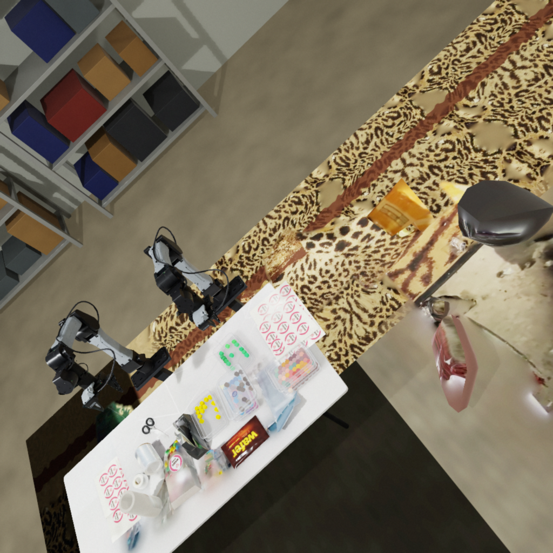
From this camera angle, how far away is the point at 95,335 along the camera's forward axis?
7.094 feet

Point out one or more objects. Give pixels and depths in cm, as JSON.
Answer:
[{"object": "sticker sheet", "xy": [109, 481], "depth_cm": 225.1}, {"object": "clear plastic container", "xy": [297, 361], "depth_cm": 197.7}, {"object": "white sticker sheets", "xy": [281, 297], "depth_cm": 223.7}]

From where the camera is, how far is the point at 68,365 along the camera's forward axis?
6.271 ft

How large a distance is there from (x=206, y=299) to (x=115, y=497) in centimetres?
92.8

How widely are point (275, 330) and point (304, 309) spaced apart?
5.77 inches

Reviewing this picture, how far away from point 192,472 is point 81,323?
27.81 inches

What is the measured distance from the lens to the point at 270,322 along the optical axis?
2.20m

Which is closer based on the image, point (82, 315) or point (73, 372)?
point (73, 372)

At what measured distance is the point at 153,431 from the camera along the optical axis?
7.413 feet

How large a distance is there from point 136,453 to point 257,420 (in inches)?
20.70

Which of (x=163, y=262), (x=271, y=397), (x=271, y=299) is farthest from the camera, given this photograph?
(x=271, y=299)

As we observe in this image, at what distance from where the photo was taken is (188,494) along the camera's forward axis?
201.8 centimetres

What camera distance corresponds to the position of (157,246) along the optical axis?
78.90 inches

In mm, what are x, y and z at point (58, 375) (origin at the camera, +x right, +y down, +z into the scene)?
(-742, 335, 1871)

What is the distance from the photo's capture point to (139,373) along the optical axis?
7.952 ft

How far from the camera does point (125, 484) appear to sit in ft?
7.25

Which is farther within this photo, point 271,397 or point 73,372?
point 271,397

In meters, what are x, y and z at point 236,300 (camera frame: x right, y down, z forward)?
(-0.175, 0.106, 2.420)
